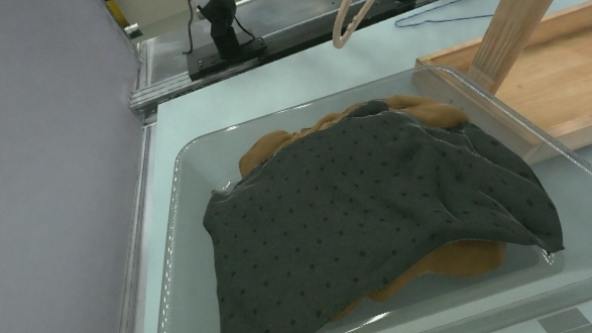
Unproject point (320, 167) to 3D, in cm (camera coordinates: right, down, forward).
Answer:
(2.8, 0.2, 28.5)

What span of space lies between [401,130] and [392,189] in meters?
0.076

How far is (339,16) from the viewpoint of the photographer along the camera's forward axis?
368mm

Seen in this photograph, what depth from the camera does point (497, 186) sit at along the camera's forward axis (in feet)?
0.784

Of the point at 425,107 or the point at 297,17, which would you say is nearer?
the point at 425,107

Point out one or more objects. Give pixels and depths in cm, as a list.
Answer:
- thin wooden hanger (356, 21): 42.3 cm
- dark dotted garment (377, 189): 26.4 cm

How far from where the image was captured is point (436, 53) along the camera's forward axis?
441 millimetres

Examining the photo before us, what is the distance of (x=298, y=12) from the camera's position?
2.733 ft

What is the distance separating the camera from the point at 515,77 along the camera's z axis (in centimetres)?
43.7

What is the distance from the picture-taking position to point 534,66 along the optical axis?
0.447m

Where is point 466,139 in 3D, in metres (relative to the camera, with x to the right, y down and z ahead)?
(0.192, -0.029, 0.275)

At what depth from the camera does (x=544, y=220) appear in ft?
0.736

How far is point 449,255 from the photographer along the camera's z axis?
24.6 centimetres

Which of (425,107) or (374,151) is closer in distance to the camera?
(374,151)

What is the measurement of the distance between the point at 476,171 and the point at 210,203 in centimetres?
30.2

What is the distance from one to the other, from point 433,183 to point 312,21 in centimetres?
70.1

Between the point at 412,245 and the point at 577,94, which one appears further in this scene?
the point at 577,94

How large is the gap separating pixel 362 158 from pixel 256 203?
0.452 ft
